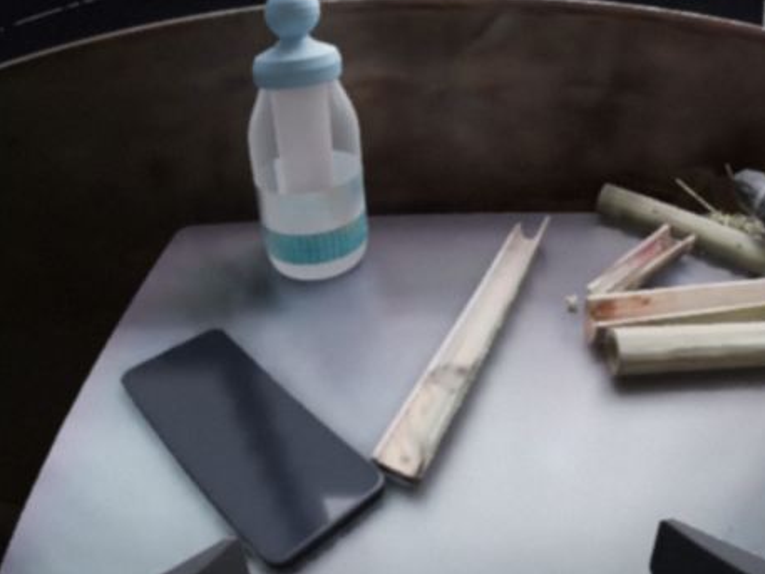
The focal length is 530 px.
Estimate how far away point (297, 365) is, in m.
0.336
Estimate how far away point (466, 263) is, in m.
0.431
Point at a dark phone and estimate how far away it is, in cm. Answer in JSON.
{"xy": [300, 467], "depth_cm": 26.1}
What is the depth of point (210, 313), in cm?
37.9
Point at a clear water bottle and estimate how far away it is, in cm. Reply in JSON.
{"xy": [292, 158], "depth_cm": 34.4}
